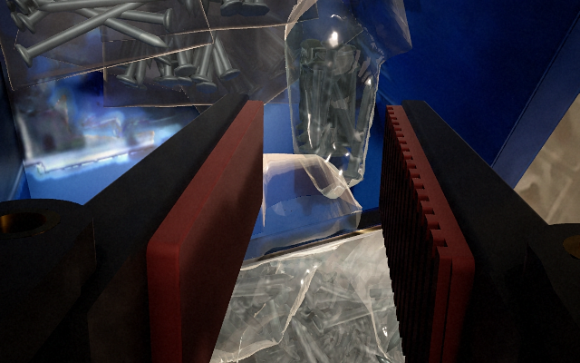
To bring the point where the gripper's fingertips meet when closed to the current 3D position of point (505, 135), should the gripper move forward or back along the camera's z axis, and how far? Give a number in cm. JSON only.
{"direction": "forward", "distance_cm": 2.0}

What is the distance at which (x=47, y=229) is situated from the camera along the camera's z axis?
46 mm

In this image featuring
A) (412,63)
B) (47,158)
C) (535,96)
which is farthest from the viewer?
(47,158)

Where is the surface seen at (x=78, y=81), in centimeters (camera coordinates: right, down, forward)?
(-7.6, -3.6, 22.7)

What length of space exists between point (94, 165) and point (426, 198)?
175mm

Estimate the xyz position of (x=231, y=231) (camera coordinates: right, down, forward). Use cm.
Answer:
(-0.8, 0.7, 8.9)

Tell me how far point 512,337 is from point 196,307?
34 millimetres

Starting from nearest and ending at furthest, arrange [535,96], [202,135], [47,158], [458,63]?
[202,135]
[535,96]
[458,63]
[47,158]

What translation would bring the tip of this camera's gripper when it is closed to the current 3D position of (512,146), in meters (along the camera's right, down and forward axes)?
(0.045, -0.004, 0.024)

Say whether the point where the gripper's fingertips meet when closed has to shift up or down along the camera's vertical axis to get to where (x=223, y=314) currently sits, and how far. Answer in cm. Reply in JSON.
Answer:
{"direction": "down", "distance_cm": 2.2}

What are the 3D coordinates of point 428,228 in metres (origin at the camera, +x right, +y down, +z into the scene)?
(0.014, 0.005, 0.065)

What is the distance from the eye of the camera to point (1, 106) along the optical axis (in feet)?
0.700

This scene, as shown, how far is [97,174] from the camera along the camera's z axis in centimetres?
22.5

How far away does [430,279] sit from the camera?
6.2 centimetres

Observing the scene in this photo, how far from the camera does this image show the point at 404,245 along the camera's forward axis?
0.083 metres

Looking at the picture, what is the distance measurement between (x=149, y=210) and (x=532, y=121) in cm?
10.2

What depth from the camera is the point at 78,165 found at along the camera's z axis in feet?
0.736

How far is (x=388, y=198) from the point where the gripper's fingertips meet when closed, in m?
0.020

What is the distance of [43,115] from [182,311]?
0.186m

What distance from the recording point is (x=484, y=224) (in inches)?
2.42

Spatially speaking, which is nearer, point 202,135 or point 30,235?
point 30,235

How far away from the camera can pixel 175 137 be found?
0.297 ft

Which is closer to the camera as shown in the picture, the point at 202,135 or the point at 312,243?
the point at 202,135

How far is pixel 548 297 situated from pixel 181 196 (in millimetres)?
42

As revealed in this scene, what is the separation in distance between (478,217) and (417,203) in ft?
0.033

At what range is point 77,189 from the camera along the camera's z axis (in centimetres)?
22.4
